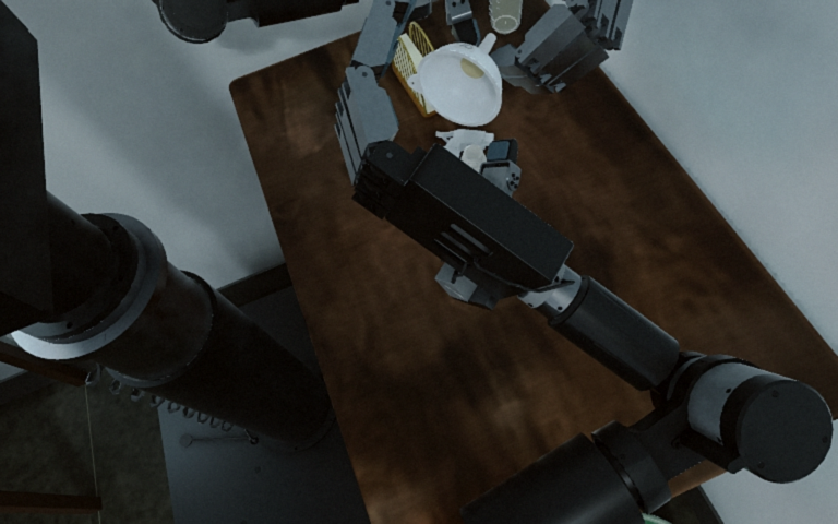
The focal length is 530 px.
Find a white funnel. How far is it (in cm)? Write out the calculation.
Location: (476, 100)
Edge pixels: (447, 44), (469, 125)
Size in the image = √((469 - 447)² + (125 - 44)²) = 84 px
Real size ≈ 8.0 cm
Distance = focal length · real size / size in the image = 530 · 8.0 / 84 = 50.5 cm
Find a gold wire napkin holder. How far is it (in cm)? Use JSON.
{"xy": [402, 78], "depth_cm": 93.1}
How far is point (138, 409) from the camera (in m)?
1.600
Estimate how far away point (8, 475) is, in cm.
155.8
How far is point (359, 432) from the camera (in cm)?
68.4
